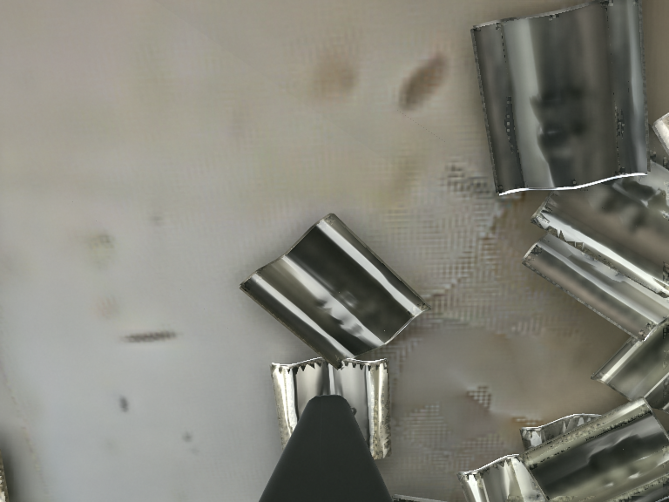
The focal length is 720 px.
Q: What distance is there between the silver clip at <365, 299> and point <161, 279> in cm?
A: Around 2.5cm, point to point.
Q: Please compare point <493, 98> and point <580, 354> and say which is nearer to the camera.
A: Point <493, 98> sits closer.
Q: Would you say the silver clip at <365, 299> sits under 20cm away from the camera?
A: yes
Q: Which of point <588, 12> or point <611, 339> is the shorter distance from the camera?
A: Point <588, 12> is nearer.
